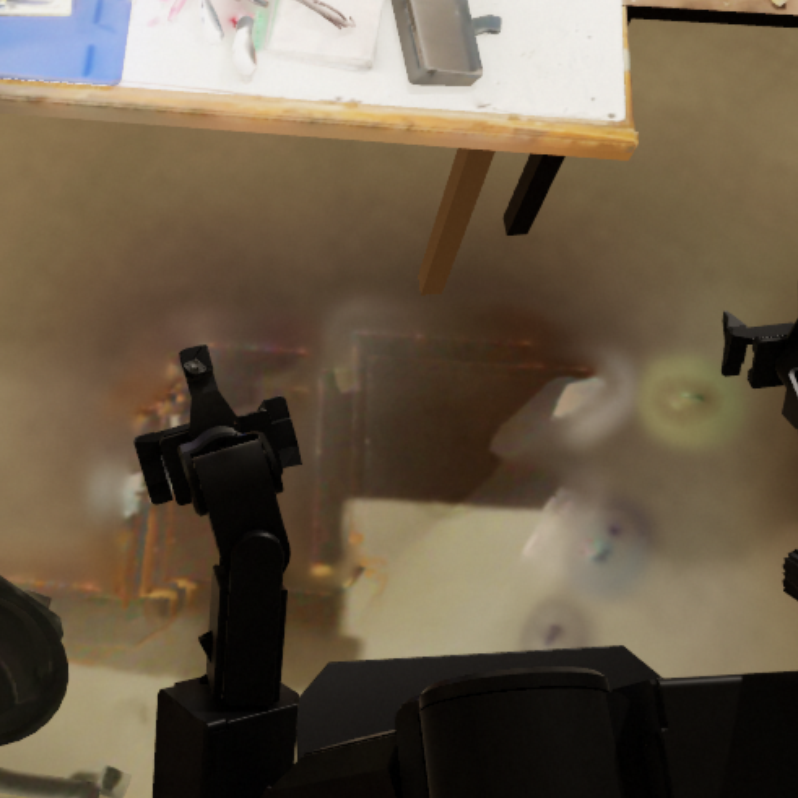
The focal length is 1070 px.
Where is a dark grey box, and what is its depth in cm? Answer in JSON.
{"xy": [447, 26], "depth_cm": 138.7}
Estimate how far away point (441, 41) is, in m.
1.378
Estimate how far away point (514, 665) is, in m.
1.733
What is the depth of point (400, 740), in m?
0.716
